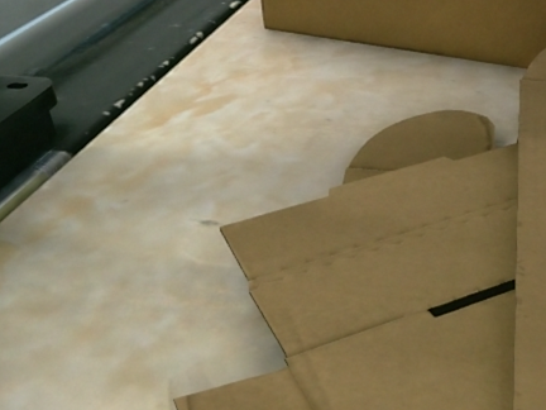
closer to camera (pixel (159, 13) vs pixel (254, 334)): pixel (254, 334)
lens-to-pixel (521, 129) distance (centimeters): 25
d(pixel (521, 129), pixel (173, 354)) (centimeters): 14
pixel (267, 206) z distance from camera (centimeters): 28
measured depth of pixel (42, 71) (centimeters): 40
closer one (pixel (173, 354), pixel (329, 392)): pixel (329, 392)
